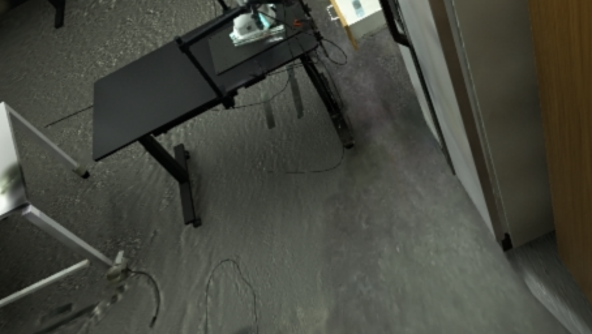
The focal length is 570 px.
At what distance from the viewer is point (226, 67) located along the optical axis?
271.9cm

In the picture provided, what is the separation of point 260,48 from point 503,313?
5.220ft

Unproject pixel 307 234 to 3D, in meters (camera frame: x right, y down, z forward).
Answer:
(0.058, 0.341, 2.920)

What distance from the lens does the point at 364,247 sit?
274.1cm

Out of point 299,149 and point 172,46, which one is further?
point 299,149

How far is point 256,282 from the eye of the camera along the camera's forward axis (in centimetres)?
288.5

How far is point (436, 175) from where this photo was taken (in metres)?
2.796

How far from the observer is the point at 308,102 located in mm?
3454

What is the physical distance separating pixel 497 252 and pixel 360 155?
2.998 ft

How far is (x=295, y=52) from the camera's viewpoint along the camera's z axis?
8.492 ft

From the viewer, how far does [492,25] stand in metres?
1.483

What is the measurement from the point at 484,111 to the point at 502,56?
20.8cm

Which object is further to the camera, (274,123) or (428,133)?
(274,123)

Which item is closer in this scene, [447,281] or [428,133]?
[447,281]

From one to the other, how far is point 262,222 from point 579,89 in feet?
6.857

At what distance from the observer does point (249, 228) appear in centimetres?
309.2

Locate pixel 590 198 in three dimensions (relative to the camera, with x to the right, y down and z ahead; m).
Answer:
(0.801, 0.088, 1.512)
